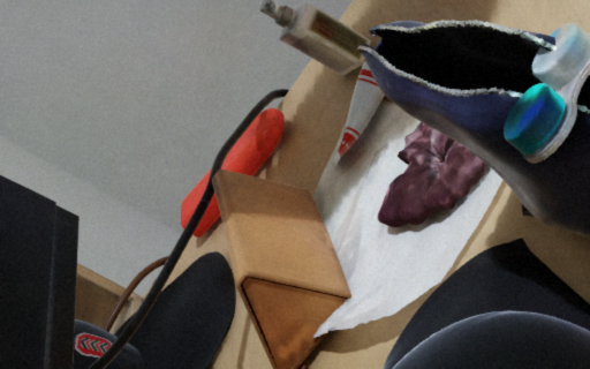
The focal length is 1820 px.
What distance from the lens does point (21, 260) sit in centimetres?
97.3

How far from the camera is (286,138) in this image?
1335mm

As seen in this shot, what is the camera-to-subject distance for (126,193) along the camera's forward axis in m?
2.246

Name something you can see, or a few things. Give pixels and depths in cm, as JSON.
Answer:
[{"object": "brown cord", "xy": [110, 325], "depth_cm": 140.2}, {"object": "black cable", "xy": [134, 325], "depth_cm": 106.4}, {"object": "brown triangular case", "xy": [294, 263], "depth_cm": 109.5}, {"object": "dark blue pouch", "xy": [449, 90], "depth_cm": 78.2}, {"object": "small white bottle", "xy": [324, 32], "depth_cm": 126.0}]

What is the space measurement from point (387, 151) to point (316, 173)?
0.108 m

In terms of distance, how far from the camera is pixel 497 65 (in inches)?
34.92

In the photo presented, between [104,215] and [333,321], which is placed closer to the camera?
[333,321]

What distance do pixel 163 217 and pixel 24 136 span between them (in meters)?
0.202

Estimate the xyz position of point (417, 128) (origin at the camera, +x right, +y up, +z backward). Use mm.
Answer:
(73, 33, -1087)

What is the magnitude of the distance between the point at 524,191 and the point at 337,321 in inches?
9.40

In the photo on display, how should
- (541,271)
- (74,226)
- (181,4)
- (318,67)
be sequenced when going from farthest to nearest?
(181,4) → (318,67) → (74,226) → (541,271)

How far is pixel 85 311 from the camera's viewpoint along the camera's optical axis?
141.9 centimetres

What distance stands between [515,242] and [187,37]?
1269mm

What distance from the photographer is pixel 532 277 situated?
2.928 ft

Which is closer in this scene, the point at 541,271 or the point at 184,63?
the point at 541,271

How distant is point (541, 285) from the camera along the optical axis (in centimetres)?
88.1

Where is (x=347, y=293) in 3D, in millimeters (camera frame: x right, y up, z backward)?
(31, -65, -1077)

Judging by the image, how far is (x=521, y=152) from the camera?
75.4cm
